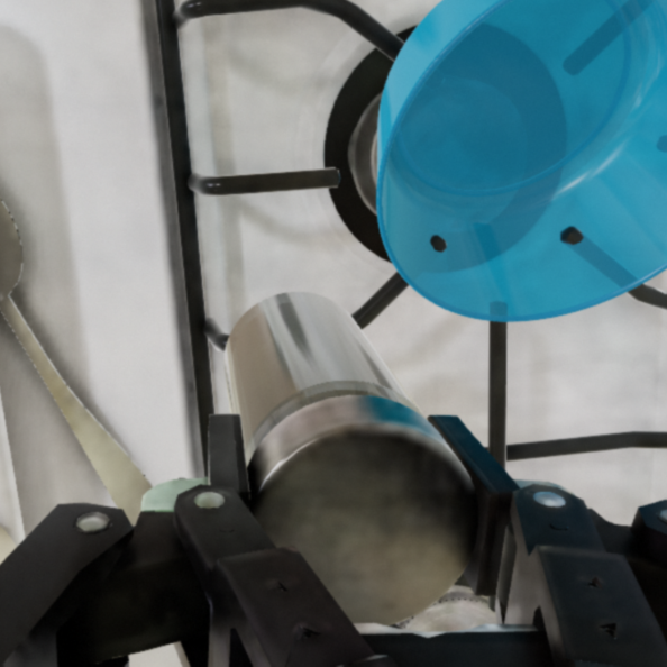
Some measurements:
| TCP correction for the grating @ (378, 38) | Right 0.031 m / up 0.098 m. |
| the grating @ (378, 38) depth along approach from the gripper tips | 0.101 m. |
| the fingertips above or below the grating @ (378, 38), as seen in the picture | Below. |
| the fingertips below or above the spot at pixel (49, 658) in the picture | Above. |
